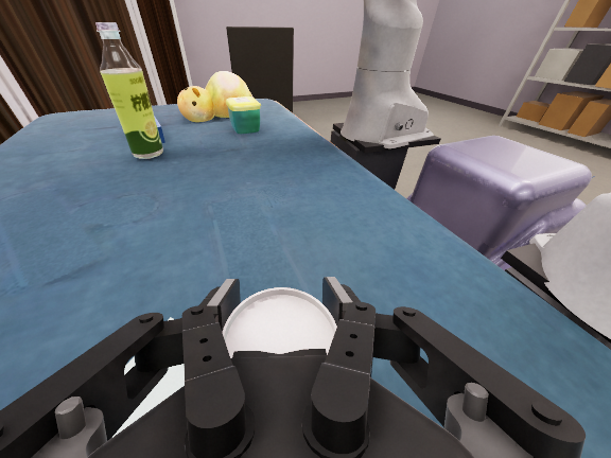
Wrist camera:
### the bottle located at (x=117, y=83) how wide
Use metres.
0.062 m

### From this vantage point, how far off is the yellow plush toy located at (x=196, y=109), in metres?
About 0.654 m.

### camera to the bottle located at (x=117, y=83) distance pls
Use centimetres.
It's about 40.1 cm away.

